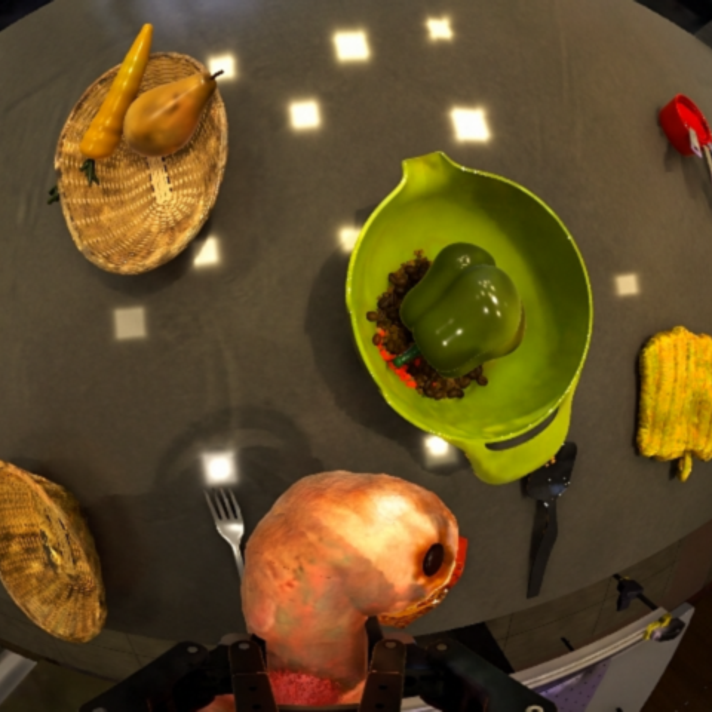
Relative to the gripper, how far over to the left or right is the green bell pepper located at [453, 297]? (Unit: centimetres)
right 8.9 centimetres
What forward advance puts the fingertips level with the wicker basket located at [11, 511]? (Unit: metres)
about 0.167 metres
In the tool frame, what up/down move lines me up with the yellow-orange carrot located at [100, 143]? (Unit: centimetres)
up 33.0 centimetres
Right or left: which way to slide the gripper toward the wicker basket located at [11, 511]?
left
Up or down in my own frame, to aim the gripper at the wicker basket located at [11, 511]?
down
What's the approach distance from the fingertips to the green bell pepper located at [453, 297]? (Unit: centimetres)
about 5.4 centimetres
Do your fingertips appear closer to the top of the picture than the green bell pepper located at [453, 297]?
no
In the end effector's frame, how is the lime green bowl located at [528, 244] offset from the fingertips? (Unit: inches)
right 6.9 inches / up 9.2 inches / forward 3.2 inches
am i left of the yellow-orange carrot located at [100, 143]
no
